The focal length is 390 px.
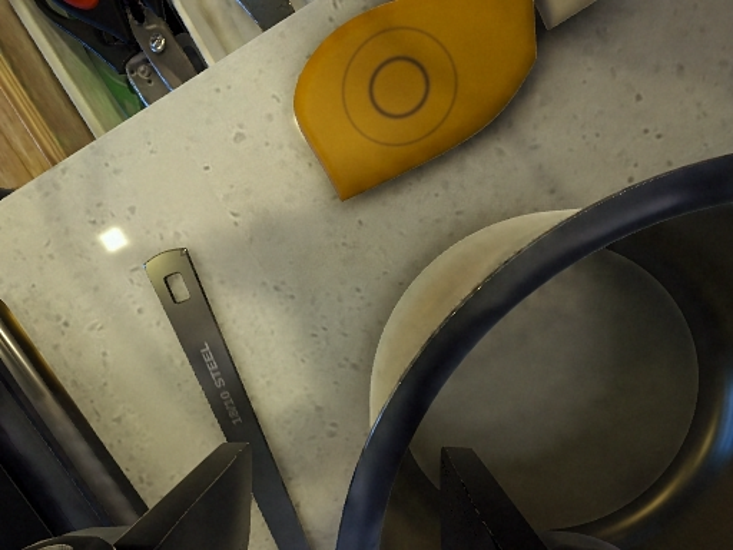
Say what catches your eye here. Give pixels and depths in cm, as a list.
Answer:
- steel ladle [239, 414]: 17.9 cm
- spatula [407, 111]: 15.7 cm
- scissors [146, 90]: 27.4 cm

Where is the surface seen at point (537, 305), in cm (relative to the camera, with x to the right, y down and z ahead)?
(7.4, 1.3, 16.8)

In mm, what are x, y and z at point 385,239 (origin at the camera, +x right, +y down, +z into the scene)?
(9, -16, 172)

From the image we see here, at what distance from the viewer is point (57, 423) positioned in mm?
174

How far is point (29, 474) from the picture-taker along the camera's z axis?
158 mm

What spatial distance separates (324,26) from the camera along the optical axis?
16.2cm

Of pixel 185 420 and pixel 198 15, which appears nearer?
pixel 185 420

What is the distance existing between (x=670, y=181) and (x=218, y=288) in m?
0.163

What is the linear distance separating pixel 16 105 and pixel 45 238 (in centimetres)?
12.5

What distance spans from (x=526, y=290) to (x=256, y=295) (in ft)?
0.434

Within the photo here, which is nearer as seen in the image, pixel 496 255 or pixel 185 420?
pixel 496 255

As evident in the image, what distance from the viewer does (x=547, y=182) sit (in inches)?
6.61

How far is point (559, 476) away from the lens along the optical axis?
0.579ft

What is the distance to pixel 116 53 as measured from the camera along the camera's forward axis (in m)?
0.272

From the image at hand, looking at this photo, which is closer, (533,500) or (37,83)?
(533,500)

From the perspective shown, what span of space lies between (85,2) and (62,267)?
20.6cm

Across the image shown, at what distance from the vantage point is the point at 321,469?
0.606ft

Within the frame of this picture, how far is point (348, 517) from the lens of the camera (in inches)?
2.87
